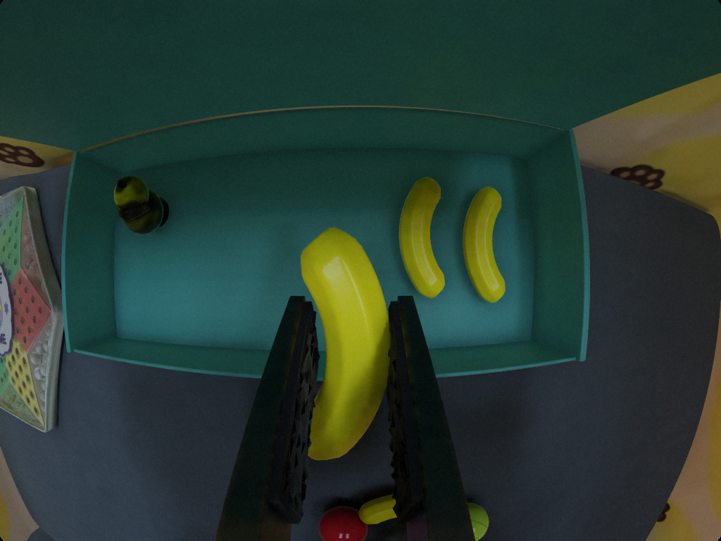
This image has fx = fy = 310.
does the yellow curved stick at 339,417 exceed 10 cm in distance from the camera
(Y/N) N.
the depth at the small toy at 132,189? 13.9 cm.
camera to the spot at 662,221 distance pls 18.3 cm.
